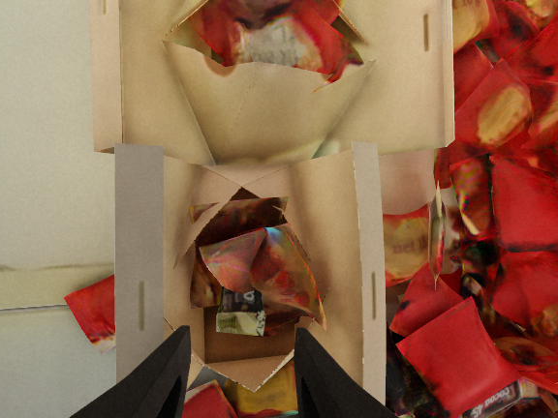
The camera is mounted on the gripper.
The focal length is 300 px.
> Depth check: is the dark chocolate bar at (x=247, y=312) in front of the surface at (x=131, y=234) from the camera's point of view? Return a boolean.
False
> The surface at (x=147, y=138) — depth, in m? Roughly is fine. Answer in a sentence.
Looking through the camera, the surface at (x=147, y=138) is about 0.14 metres away.
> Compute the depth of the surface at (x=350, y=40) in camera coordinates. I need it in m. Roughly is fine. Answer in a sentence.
From the viewpoint of this photo, the surface at (x=350, y=40) is 0.19 metres away.
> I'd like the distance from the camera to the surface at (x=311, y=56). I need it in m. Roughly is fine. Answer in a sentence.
Relative to the camera, the surface at (x=311, y=56) sits at a depth of 0.17 metres.
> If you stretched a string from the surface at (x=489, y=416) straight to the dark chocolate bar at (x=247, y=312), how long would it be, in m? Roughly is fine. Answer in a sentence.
A straight line from the surface at (x=489, y=416) to the dark chocolate bar at (x=247, y=312) would be 0.18 metres long.
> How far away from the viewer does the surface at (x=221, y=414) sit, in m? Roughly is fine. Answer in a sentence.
From the viewpoint of this photo, the surface at (x=221, y=414) is 0.19 metres away.
